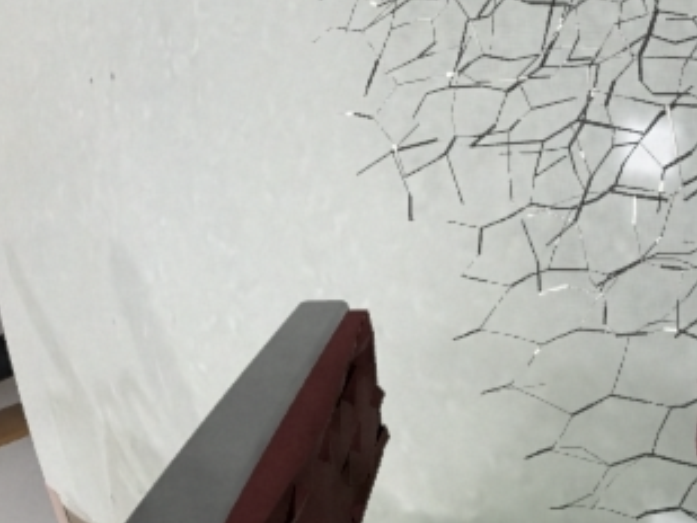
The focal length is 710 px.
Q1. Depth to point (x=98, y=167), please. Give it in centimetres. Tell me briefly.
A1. Looks like 30.5 cm.

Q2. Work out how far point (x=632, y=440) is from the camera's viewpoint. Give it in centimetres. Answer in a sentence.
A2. Point (x=632, y=440) sits about 14.2 cm away.

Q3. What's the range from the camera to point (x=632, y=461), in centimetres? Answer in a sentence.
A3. Its depth is about 14.3 cm.

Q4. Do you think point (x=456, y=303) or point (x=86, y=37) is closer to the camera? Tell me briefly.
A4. Closer: point (x=456, y=303)

